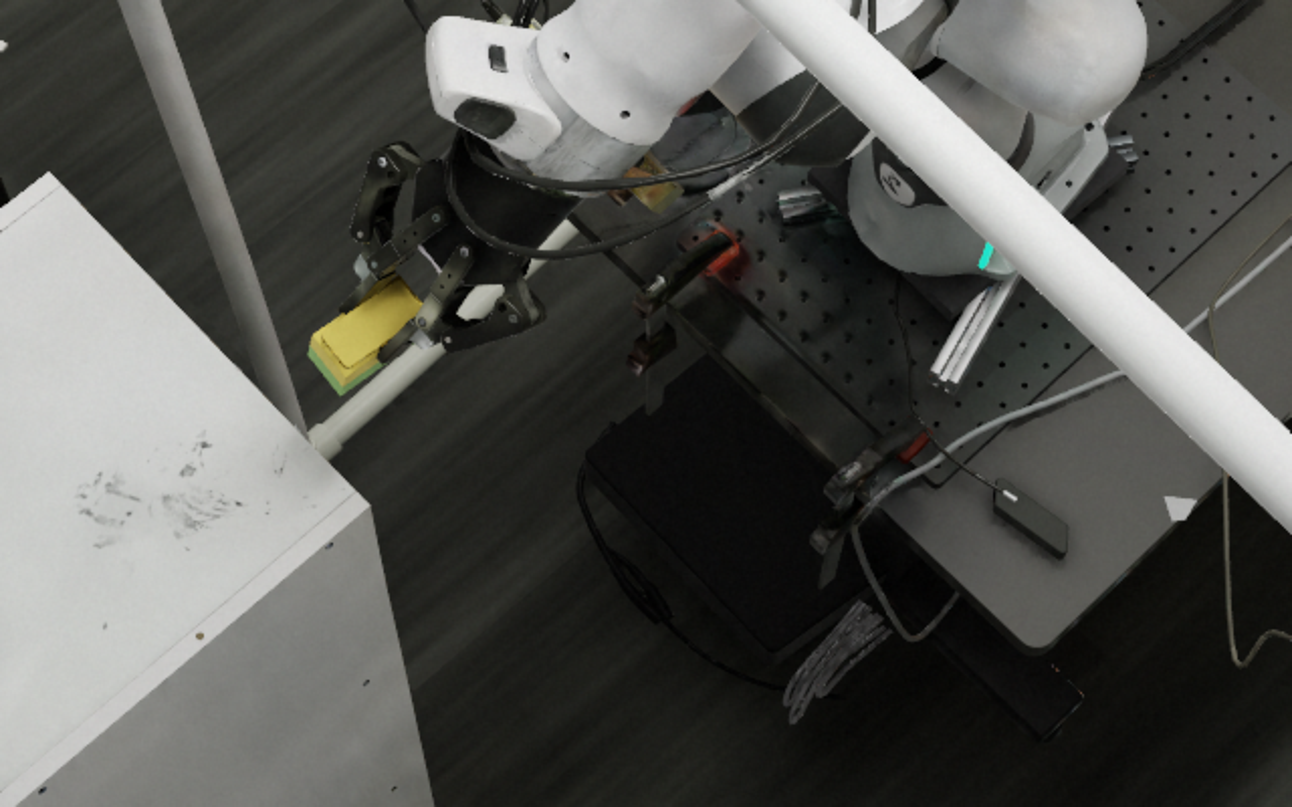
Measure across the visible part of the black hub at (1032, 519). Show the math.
True size ≈ 7.3 cm
Edge pixels: (993, 491), (1067, 545)
Size in the image = √((1067 − 993)² + (545 − 491)²) = 92 px
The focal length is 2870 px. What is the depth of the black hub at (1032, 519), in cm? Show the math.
Depth = focal length × true size ÷ size in the image = 2870 × 7.3 ÷ 92 = 227.7 cm
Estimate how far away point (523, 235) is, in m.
1.585
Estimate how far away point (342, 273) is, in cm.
335.2
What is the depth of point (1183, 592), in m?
3.222
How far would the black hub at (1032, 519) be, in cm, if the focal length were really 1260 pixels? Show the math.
Depth = focal length × true size ÷ size in the image = 1260 × 7.3 ÷ 92 = 100.0 cm
